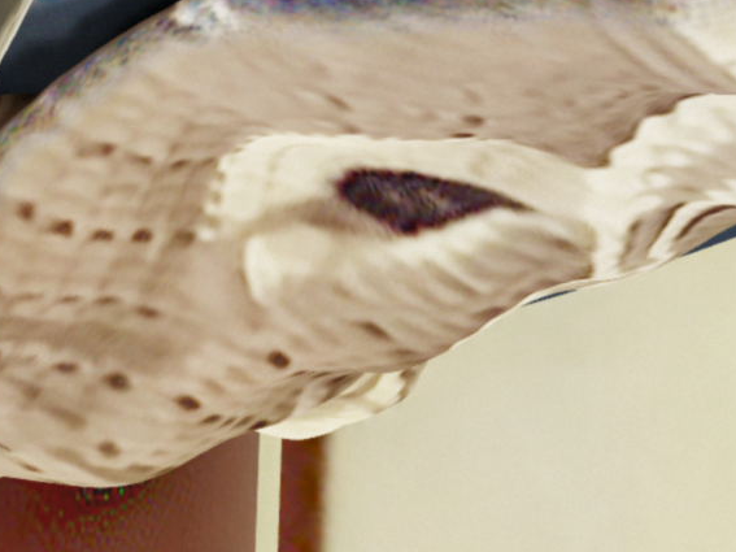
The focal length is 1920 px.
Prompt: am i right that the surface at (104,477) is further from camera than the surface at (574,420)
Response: No

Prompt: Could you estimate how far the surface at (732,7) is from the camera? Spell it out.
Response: Three hundred forty millimetres

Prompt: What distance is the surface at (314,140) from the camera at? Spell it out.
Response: Four hundred twenty-five millimetres

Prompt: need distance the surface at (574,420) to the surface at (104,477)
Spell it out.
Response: Three hundred sixty-eight millimetres

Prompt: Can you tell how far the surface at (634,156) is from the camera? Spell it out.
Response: Four hundred two millimetres

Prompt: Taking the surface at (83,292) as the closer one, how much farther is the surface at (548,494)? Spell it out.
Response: Three hundred seventy-two millimetres

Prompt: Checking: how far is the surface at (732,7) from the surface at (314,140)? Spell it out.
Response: One hundred fifteen millimetres

